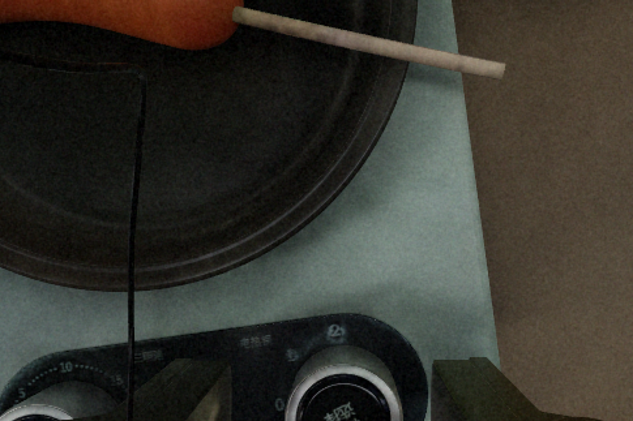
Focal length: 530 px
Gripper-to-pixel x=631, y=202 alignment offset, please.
4.8 inches to the right, 2.1 inches up

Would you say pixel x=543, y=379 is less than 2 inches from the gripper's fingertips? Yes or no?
no

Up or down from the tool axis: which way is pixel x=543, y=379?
down

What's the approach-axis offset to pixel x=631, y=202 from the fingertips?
2.7 inches

